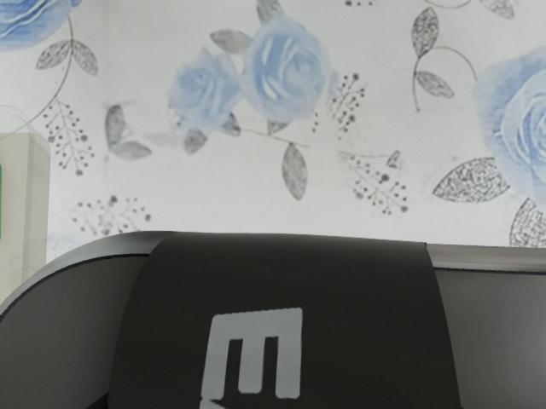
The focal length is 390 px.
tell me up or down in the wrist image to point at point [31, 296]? up
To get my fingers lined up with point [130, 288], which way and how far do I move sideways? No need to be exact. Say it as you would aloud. left: five centimetres
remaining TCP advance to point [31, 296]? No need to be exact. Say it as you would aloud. three centimetres
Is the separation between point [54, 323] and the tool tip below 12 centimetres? yes
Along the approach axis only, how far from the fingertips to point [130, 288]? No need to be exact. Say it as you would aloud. four centimetres
